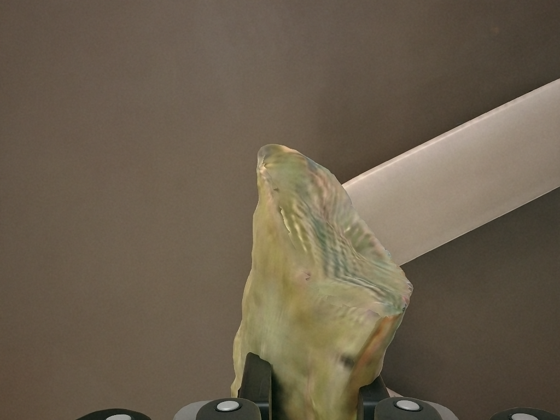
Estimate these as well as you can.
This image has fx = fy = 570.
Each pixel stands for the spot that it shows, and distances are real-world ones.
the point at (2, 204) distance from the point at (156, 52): 4 in
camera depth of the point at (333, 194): 6 in
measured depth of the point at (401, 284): 5 in
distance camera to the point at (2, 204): 11 in
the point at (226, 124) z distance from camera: 10 in
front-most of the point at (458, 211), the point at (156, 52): the point at (458, 211)
